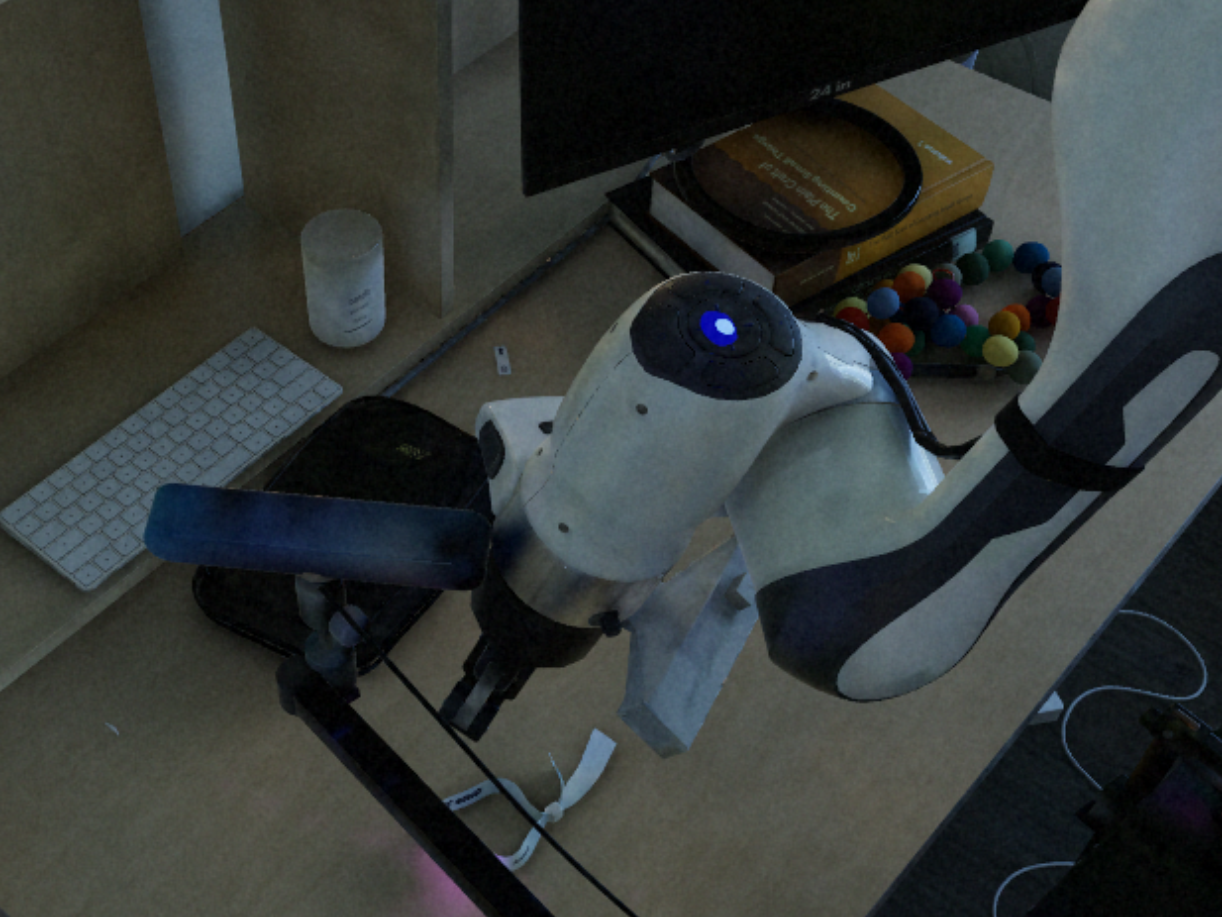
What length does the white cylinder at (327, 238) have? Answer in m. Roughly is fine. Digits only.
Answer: 0.1
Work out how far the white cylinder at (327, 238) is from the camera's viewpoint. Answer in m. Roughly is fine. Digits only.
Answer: 1.2
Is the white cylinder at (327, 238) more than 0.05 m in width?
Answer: Yes
